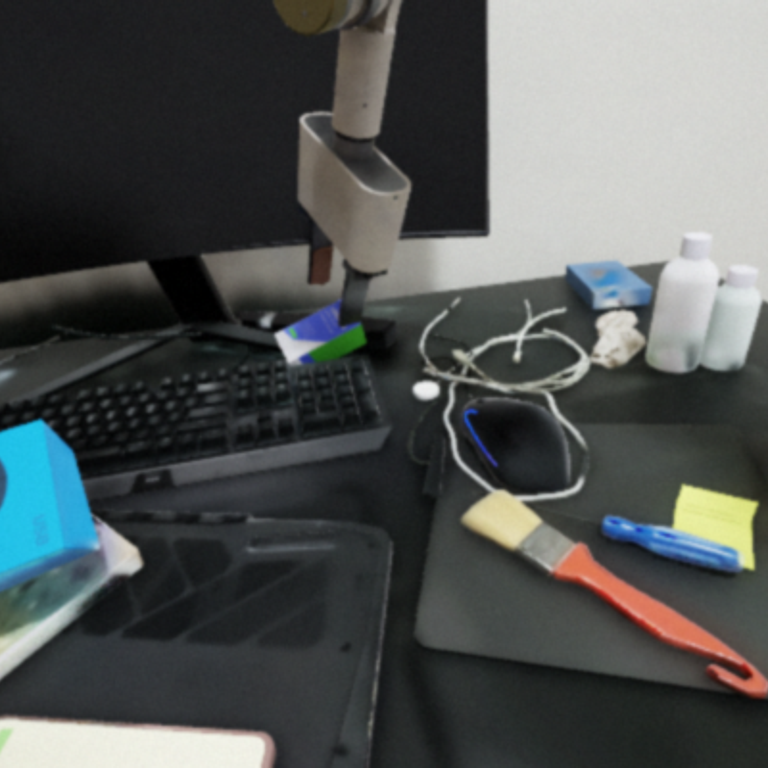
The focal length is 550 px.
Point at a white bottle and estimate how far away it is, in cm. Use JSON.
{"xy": [676, 294], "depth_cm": 54.4}
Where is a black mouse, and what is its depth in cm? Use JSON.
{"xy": [527, 465], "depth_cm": 43.5}
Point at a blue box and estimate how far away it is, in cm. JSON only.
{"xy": [2, 502], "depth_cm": 31.5}
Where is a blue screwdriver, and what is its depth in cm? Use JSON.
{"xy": [659, 538], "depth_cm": 37.3}
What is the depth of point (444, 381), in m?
0.612
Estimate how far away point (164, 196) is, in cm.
63.5
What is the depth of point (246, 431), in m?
0.509
